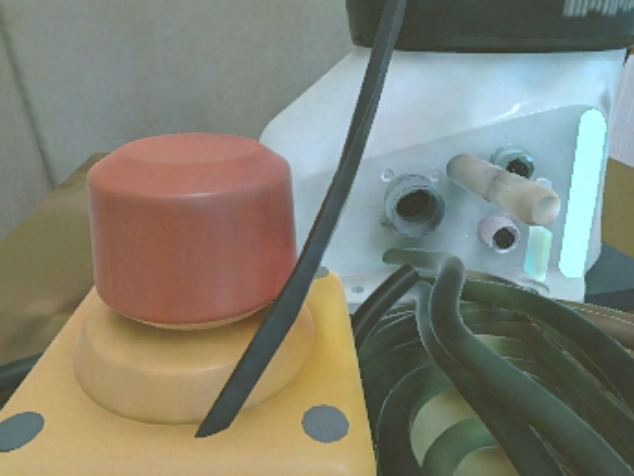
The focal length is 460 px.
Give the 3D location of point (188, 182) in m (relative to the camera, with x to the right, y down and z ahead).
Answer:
(-0.021, -0.009, 0.077)

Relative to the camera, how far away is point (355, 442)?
0.082m

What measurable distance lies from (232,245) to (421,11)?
0.153 m

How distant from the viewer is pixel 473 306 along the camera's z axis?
0.184 meters

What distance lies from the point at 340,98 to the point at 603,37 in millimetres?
107

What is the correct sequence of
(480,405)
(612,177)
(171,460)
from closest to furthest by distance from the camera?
(171,460), (480,405), (612,177)

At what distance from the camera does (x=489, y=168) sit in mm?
174

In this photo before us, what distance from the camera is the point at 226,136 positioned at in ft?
0.330

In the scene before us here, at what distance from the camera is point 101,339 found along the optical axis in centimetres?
9.0

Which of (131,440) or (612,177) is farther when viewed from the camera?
(612,177)

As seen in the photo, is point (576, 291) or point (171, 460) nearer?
point (171, 460)

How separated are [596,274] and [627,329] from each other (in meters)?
0.065

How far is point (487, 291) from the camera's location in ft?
0.572

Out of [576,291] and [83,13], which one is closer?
[576,291]

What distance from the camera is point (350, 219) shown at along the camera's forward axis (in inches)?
8.25

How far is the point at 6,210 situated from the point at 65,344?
63.5cm

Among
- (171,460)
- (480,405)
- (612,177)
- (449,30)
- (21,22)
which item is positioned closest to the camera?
(171,460)

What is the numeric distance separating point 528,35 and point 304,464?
0.588ft

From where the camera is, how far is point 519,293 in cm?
16.4

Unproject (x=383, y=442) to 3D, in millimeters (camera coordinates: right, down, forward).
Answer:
(19, 60, 133)

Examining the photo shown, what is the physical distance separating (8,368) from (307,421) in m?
0.134

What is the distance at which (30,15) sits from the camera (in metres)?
0.678

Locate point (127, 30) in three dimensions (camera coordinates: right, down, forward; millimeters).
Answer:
(-280, -305, 706)
